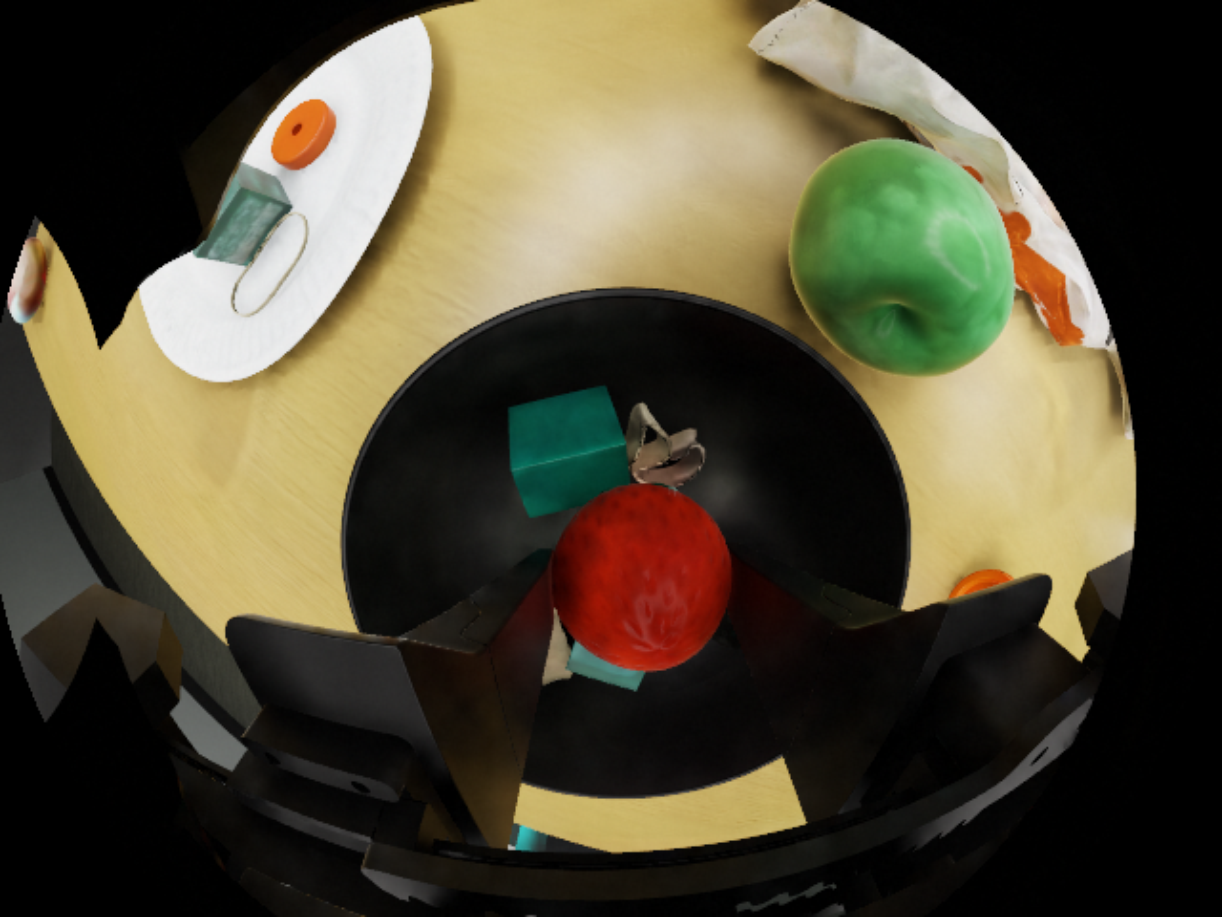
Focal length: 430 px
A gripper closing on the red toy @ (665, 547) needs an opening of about 0.04 m.
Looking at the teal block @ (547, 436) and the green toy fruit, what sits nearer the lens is the green toy fruit.
